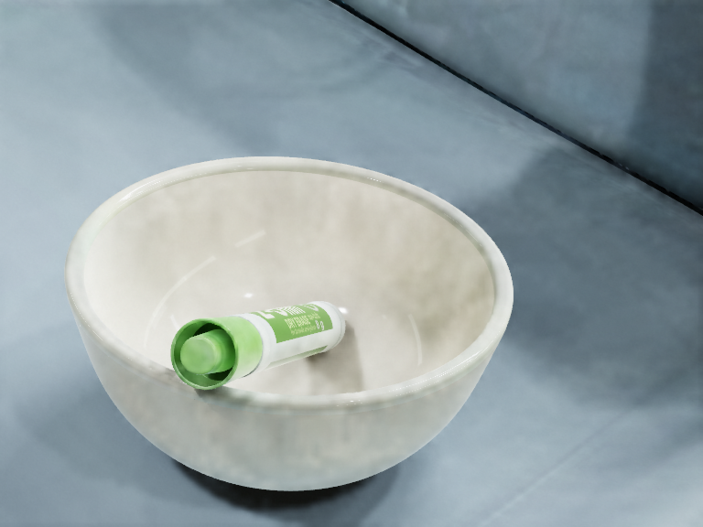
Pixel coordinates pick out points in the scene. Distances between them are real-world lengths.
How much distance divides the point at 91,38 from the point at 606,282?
0.266 metres

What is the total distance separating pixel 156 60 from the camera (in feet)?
1.899

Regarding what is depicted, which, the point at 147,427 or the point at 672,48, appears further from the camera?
the point at 672,48

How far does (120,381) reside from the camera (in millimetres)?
334

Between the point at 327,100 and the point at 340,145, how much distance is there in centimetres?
3.8

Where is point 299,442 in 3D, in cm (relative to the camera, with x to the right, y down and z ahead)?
(-1.3, 4.6, 32.5)

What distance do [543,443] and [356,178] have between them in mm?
106

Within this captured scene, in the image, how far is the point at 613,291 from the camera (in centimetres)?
47.6

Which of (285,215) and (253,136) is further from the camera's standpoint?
(253,136)

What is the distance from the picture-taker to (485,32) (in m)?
0.602

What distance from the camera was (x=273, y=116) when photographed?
21.85 inches

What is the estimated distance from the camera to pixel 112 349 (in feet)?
1.073

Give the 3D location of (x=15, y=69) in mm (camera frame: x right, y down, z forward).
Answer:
(-148, -85, 549)

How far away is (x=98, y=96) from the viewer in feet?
1.796

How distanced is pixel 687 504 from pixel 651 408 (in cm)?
6.8

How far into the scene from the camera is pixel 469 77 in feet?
2.024

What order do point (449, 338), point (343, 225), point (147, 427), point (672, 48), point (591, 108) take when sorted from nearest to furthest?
point (147, 427)
point (449, 338)
point (343, 225)
point (672, 48)
point (591, 108)
